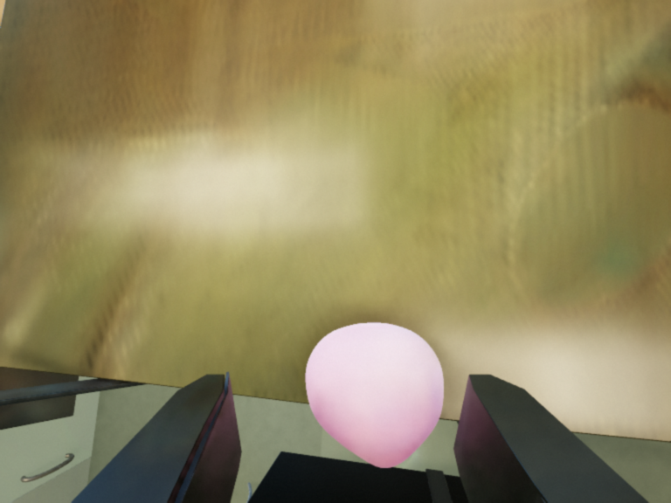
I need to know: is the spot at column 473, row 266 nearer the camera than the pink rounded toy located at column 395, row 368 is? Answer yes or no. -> No.
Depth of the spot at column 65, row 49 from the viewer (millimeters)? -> About 163 mm.
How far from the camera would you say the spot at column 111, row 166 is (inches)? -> About 5.9 in.
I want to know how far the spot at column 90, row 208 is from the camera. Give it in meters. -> About 0.149 m.
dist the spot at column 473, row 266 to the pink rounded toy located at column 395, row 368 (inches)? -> About 2.3 in.
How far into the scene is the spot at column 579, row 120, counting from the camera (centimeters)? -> About 11.9 cm.
